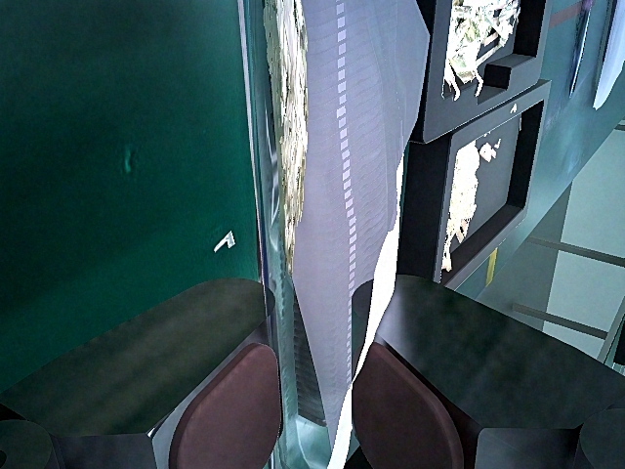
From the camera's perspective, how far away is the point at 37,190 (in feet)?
0.590

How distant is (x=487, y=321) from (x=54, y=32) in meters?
0.135

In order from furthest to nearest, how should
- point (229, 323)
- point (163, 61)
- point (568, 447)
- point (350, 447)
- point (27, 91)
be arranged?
point (350, 447) > point (163, 61) > point (27, 91) > point (229, 323) > point (568, 447)

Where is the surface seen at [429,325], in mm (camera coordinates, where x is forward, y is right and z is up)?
(120, 22, -17)

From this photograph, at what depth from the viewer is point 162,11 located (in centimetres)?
20.1

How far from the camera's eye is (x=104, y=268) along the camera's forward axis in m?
0.208

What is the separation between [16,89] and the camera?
16.7 centimetres

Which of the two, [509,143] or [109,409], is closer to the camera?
[109,409]

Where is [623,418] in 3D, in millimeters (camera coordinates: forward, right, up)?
(95, 47, -28)

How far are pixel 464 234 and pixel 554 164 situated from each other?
31.9 centimetres

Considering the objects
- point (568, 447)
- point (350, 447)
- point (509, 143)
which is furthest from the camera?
point (509, 143)

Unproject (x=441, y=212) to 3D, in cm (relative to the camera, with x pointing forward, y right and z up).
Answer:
(38.7, 7.9, 1.3)

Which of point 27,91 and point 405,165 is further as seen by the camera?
point 405,165

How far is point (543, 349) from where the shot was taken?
11.2cm

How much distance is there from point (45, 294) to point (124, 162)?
47mm

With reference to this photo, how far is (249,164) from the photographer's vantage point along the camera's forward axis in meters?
0.258

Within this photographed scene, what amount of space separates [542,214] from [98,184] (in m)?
0.659

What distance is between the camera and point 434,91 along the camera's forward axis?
1.088 ft

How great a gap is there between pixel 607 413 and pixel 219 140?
0.175m

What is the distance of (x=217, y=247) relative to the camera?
0.826 ft

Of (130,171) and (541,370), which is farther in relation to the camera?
(130,171)

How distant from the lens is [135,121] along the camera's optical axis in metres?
0.203

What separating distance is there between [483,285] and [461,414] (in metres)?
0.539
